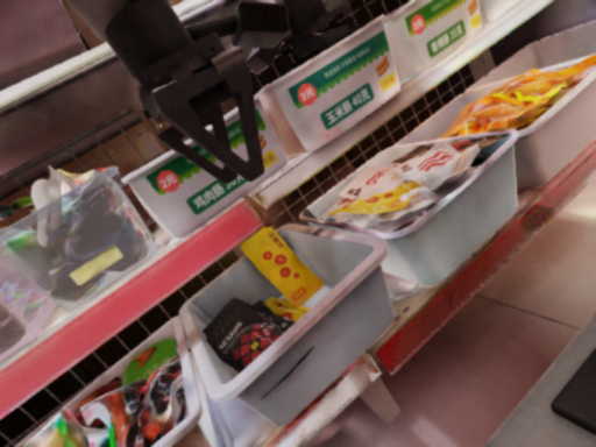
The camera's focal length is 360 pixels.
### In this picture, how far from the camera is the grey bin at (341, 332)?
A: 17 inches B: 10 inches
A

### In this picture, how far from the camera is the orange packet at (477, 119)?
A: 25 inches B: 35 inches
A

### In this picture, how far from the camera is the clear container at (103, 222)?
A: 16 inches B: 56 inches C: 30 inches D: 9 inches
A

